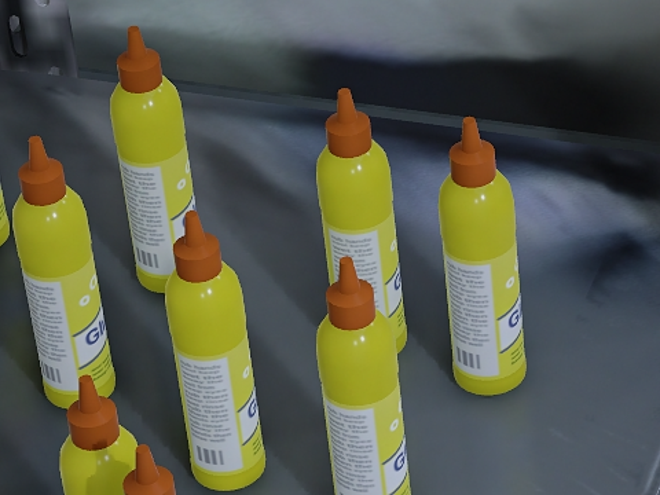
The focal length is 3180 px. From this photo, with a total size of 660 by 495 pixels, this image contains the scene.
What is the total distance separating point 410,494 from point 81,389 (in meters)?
0.15

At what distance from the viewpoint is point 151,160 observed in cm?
121.7

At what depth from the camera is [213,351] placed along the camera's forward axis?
3.674 ft

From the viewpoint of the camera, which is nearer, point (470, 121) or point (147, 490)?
point (147, 490)

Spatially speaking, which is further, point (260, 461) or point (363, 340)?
point (260, 461)

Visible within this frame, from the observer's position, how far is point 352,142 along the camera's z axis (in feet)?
3.79

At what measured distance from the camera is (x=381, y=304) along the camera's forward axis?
3.918 feet

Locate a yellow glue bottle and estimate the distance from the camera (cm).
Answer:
(351, 360), 108.0 cm

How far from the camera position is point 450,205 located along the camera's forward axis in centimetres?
113.9

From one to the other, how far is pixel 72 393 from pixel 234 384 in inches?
3.66

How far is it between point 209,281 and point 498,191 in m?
0.11

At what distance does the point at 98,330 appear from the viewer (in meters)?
1.19

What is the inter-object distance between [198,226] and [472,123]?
0.11m

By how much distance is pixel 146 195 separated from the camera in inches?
48.31

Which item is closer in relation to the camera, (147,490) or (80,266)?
(147,490)

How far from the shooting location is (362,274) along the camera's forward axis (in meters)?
1.18

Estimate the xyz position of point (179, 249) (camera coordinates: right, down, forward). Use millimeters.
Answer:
(-52, 1, 1106)

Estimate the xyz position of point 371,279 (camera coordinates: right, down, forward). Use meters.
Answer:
(0.016, 0.012, 1.186)
